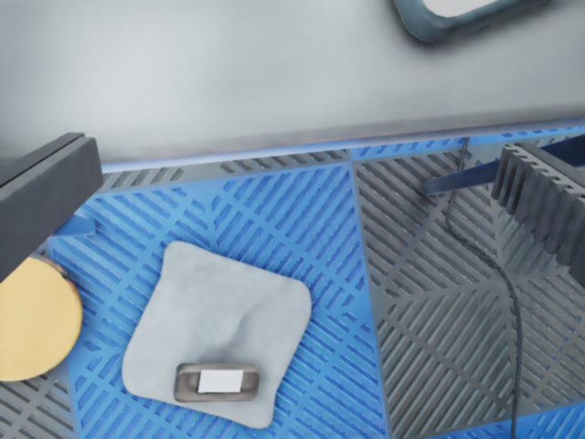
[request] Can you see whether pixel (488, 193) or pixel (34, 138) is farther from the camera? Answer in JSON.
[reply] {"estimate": "pixel (488, 193)"}
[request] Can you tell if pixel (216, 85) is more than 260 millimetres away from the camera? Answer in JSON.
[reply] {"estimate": false}
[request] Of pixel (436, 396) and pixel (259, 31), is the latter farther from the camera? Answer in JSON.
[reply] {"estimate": false}
